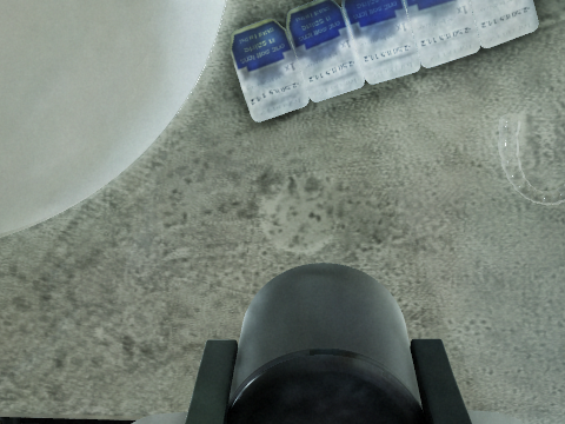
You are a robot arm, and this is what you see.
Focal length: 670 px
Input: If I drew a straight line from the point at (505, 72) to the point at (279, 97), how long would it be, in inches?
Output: 4.6in
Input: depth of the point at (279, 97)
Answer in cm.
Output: 33.4cm
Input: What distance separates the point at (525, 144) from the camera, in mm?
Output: 348mm
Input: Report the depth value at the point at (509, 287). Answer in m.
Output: 0.371m
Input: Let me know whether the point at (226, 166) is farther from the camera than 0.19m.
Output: yes
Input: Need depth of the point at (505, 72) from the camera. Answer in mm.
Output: 338mm
